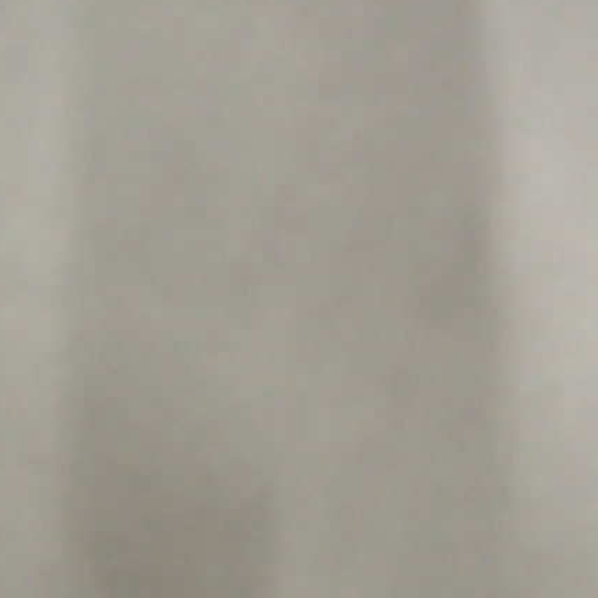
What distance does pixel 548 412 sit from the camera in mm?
132

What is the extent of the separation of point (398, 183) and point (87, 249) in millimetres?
40

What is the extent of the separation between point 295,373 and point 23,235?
0.124 feet

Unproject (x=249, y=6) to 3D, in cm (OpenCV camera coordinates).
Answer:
(-0.6, -3.8, 14.8)

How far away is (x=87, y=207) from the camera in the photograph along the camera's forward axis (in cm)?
14.0

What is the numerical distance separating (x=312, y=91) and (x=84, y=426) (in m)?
0.051

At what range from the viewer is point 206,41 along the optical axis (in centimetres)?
14.6

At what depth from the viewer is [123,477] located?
0.130m

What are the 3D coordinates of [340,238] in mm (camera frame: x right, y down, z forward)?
(5, -8, 139)

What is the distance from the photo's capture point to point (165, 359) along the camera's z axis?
0.135m

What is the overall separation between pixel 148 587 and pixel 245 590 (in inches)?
0.44

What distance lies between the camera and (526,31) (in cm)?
14.7

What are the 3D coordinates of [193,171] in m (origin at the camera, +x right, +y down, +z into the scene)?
(-0.013, -0.016, 0.141)

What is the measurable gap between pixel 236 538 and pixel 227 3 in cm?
6.9

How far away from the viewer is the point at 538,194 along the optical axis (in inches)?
5.52

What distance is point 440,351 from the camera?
13.5 cm

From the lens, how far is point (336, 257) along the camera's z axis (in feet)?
0.453

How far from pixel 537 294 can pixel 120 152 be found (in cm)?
5.5
